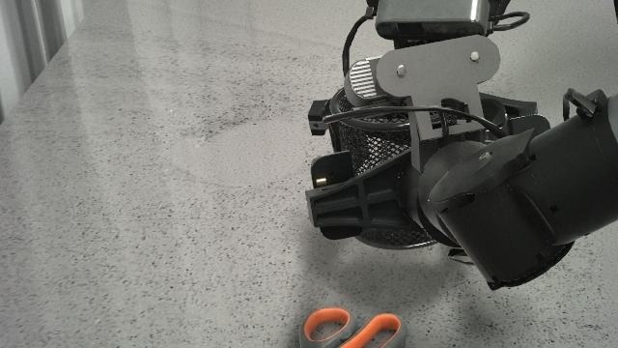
* **estimated depth of the spot at [118, 274]:** 1184 millimeters
* **Distance (the spot at [89, 333], the spot at [515, 261]):** 426 millimeters
* **camera range to the spot at [359, 249]:** 1180 millimeters
* **closer: the spot at [179, 19] or the spot at [89, 333]:** the spot at [89, 333]
* **nearer of the spot at [515, 261] and the spot at [63, 175]:** the spot at [515, 261]
